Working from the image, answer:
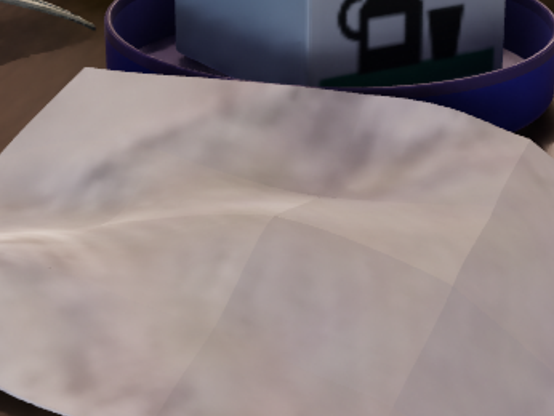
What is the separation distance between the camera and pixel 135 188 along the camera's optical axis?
0.457m

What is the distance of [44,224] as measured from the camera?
447 mm

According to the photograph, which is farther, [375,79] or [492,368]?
[375,79]

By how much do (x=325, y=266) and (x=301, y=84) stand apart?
0.315 ft

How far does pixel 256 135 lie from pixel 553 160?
5.5 centimetres

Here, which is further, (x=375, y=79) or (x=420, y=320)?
(x=375, y=79)

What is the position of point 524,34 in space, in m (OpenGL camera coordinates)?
(0.053, 0.037, -0.549)

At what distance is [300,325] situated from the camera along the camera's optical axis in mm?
410

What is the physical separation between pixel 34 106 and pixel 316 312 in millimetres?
128

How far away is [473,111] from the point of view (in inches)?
19.55

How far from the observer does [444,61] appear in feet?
1.726

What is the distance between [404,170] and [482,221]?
0.028 metres

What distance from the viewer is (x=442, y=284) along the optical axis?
0.424m

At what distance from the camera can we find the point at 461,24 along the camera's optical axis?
52.6 centimetres

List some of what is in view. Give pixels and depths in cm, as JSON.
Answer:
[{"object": "white napkin", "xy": [322, 232], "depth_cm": 42.6}]

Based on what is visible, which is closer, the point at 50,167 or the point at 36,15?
the point at 50,167

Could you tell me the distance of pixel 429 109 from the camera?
1.575 feet

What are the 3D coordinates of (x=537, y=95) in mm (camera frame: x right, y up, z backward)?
(52, 23, -512)
